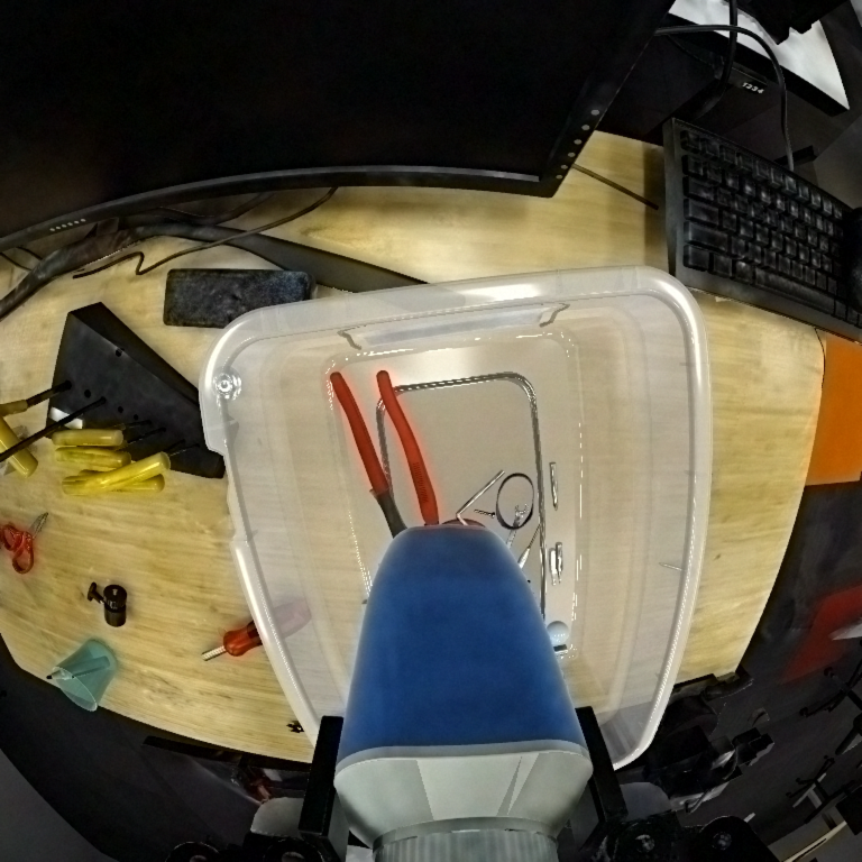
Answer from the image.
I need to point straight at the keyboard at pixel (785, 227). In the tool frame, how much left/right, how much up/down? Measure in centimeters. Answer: 28.9 centimeters to the right; 21.4 centimeters up
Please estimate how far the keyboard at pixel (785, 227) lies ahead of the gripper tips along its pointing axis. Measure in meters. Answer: about 0.196 meters
